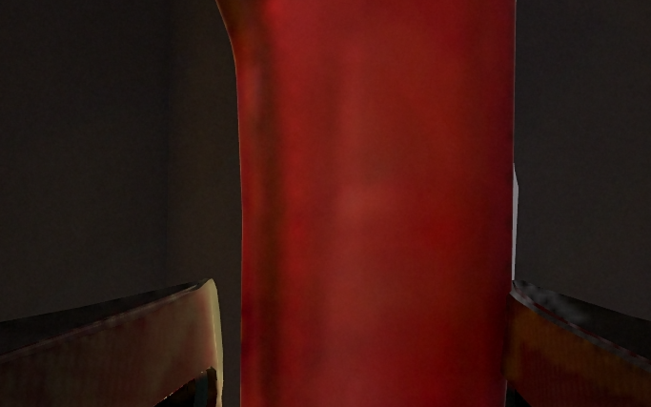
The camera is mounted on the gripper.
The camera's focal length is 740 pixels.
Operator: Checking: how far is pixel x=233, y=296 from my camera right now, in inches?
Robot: about 5.7 in
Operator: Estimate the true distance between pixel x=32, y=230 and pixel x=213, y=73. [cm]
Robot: about 4.7 cm
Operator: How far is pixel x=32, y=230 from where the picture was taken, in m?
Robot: about 0.123 m
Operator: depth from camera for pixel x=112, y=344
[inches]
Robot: about 2.3 in
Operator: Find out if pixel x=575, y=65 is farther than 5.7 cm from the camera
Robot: yes
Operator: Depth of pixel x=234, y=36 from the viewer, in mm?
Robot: about 85 mm
